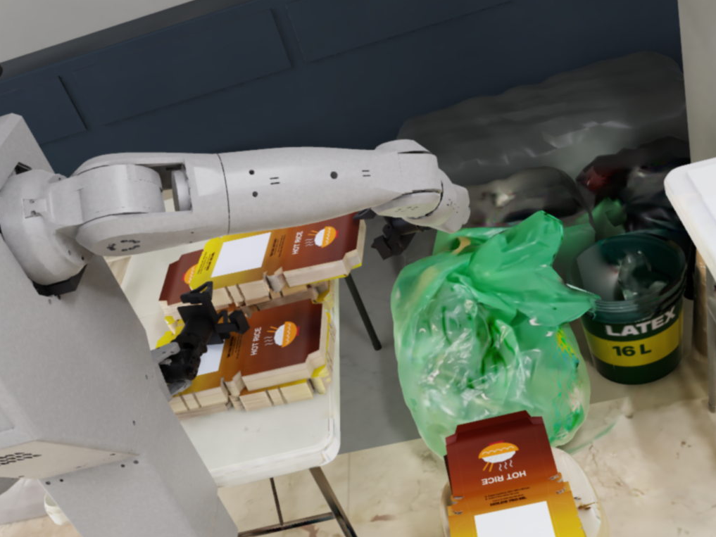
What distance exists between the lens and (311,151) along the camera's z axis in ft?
3.830

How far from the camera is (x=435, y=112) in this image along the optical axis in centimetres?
336.7

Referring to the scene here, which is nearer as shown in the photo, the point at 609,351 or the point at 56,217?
the point at 56,217

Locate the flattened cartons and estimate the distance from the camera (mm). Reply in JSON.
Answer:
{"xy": [483, 473], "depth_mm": 1656}

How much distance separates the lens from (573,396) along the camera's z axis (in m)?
2.173

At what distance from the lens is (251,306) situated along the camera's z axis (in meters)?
1.892

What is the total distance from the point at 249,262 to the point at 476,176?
1.427 meters

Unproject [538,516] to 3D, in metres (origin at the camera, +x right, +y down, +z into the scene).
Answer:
(0.333, 0.458, 1.539)

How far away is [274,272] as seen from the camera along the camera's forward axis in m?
1.775

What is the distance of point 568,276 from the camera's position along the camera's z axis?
2.375 meters

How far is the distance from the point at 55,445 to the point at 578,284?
1.732 meters

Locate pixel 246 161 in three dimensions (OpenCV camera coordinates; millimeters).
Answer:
(-150, -145, 1131)

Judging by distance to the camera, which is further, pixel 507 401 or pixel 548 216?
pixel 548 216

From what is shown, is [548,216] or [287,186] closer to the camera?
[287,186]

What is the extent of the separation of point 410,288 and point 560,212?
2.290 feet

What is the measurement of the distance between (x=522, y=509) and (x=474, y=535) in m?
0.104

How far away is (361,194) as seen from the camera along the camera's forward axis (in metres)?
1.181

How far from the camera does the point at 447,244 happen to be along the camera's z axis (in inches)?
101.40
